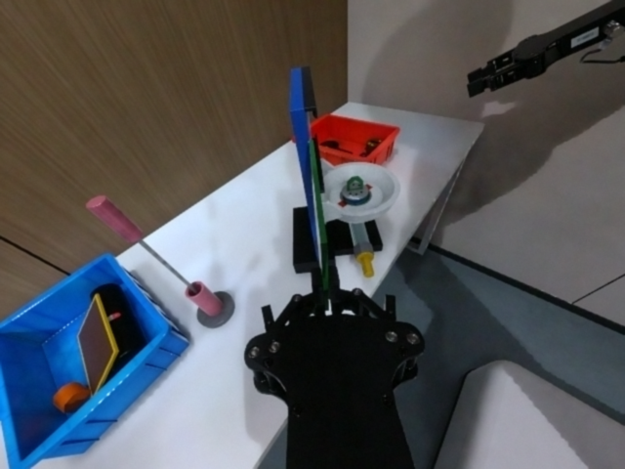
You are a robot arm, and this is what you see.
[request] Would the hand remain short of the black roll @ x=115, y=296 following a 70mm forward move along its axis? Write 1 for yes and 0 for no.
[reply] 1
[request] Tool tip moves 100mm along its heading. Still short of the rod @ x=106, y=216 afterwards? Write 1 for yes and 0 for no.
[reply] 0
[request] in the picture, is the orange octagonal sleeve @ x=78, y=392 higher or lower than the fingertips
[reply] Lower
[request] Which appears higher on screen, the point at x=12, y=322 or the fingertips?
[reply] The fingertips
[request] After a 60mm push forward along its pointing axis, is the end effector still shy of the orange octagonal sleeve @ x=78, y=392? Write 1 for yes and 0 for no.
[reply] 0
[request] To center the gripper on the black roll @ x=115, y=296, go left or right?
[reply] Left
